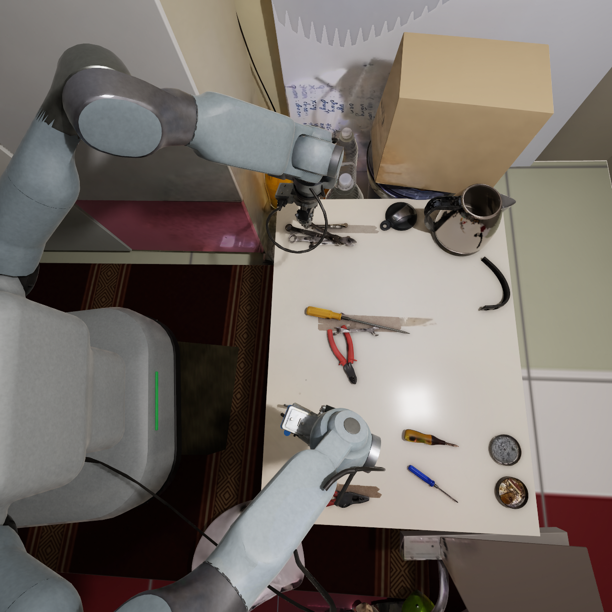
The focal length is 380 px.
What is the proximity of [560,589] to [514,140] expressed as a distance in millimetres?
1000

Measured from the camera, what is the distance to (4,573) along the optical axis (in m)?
0.427

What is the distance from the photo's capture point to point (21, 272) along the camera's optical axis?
0.589 metres

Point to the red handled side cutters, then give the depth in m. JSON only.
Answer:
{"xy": [351, 352], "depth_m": 0.969}

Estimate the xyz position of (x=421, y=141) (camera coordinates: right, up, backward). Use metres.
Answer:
(0.271, 0.386, -0.882)

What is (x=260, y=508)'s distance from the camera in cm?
44.2

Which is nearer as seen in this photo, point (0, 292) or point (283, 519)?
point (283, 519)

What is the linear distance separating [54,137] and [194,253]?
3.180 feet

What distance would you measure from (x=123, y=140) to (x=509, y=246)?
1.319 meters

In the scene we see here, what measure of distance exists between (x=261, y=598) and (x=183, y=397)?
24.04 inches

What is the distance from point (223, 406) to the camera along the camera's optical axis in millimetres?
1246

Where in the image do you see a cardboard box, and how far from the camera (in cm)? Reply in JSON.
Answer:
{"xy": [456, 134], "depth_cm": 84.5}

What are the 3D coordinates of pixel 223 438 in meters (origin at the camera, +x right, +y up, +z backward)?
(-0.268, -0.429, -1.219)

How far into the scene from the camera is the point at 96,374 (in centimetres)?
74.2

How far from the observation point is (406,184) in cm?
104.1

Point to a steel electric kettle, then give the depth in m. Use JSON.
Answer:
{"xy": [463, 219], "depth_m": 0.904}

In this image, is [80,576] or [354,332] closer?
[354,332]

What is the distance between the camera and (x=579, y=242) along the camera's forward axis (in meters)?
1.353

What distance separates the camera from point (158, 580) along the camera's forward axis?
3.825ft

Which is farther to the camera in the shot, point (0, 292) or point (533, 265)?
point (533, 265)
